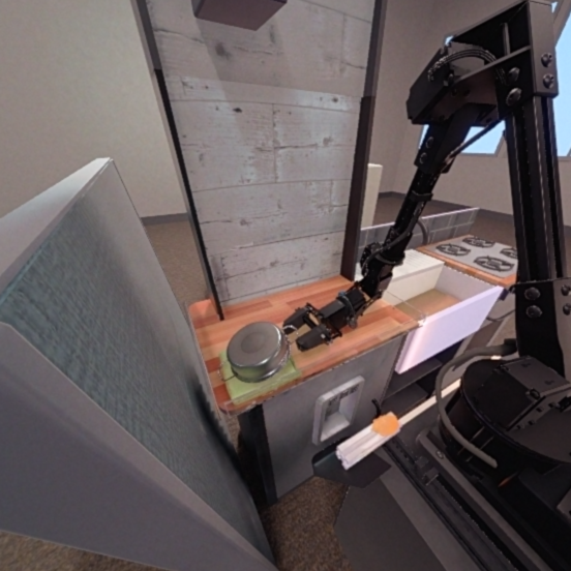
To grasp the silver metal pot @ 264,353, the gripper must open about 9 cm.
